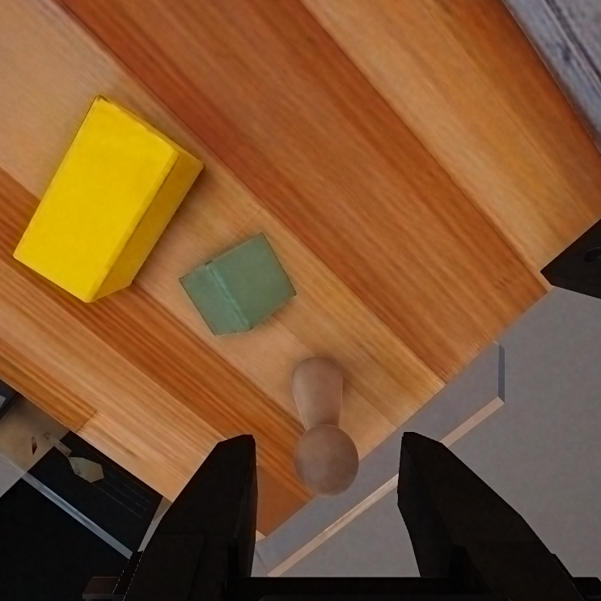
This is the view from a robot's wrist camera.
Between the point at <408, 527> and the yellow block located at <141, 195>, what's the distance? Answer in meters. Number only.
0.126
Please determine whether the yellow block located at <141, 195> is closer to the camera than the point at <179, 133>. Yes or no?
Yes
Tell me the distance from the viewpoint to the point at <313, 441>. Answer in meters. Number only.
0.100
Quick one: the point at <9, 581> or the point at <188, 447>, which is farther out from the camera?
point at <9, 581>
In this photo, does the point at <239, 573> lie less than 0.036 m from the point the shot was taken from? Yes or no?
No
